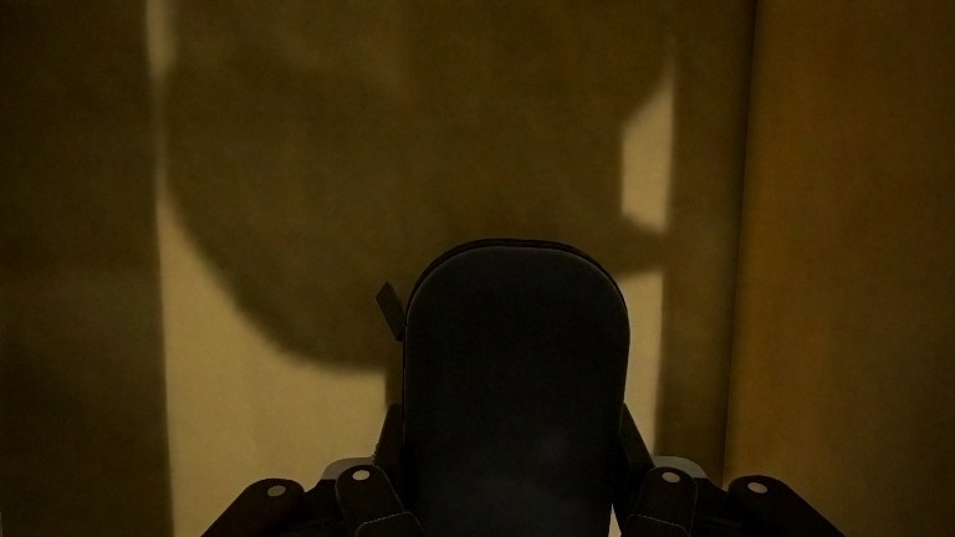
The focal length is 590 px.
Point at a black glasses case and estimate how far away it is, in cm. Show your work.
Pixel: (489, 325)
Edge pixels: (401, 387), (625, 387)
Size in the image = 625 - 401 = 224 px
Actual size ≈ 5.8 cm
Depth = focal length * actual size / size in the image = 590 * 5.8 / 224 = 15.3 cm
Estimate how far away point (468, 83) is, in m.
0.221
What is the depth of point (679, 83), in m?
0.216
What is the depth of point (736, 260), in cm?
22.3
